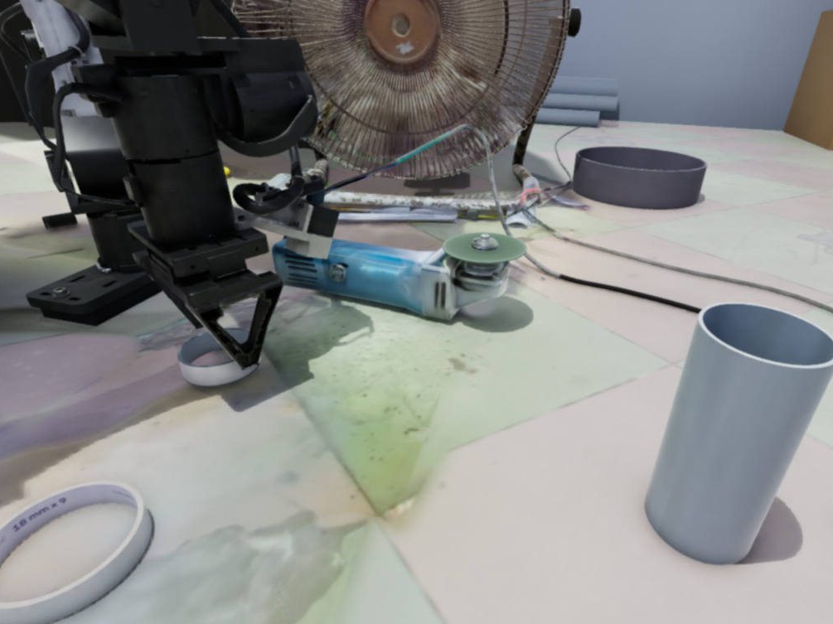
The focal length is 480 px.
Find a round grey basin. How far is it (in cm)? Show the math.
Location: (593, 180)
Edge pixels: (573, 170), (701, 185)
Apparent span = sqrt((701 - 573)^2 + (185 - 170)^2) = 129 px
Physical span ≈ 23.8 cm
Distance from the camera = focal length * physical span / apparent span = 480 * 23.8 / 129 = 88.6 cm
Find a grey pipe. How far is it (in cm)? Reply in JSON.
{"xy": [706, 461], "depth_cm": 23.8}
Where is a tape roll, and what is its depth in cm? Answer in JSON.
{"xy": [118, 568], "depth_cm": 24.1}
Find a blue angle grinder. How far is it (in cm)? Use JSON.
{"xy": [410, 284], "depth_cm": 48.0}
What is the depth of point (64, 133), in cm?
46.1
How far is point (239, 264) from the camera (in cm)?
33.5
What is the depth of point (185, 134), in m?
0.304
